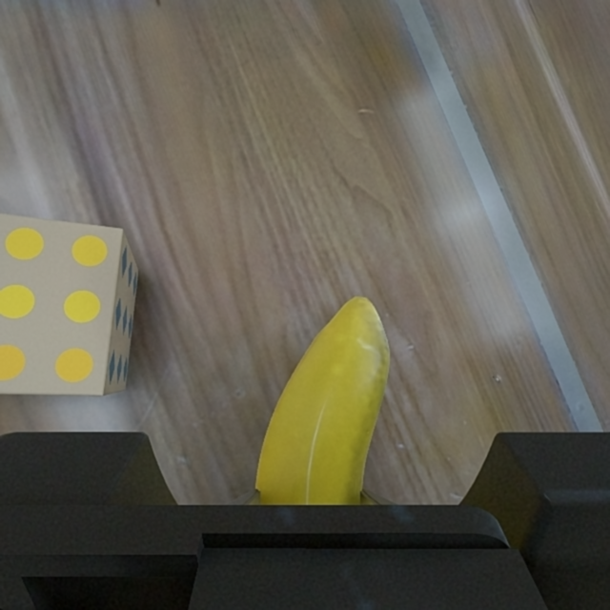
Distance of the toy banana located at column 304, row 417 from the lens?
Approx. 5.7in
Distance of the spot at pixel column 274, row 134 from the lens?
Approx. 8.8in
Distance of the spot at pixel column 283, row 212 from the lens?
Approx. 8.6in
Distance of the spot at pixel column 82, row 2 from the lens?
Approx. 8.1in
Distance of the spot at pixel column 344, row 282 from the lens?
Approx. 8.7in
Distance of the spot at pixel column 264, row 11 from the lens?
Approx. 9.3in
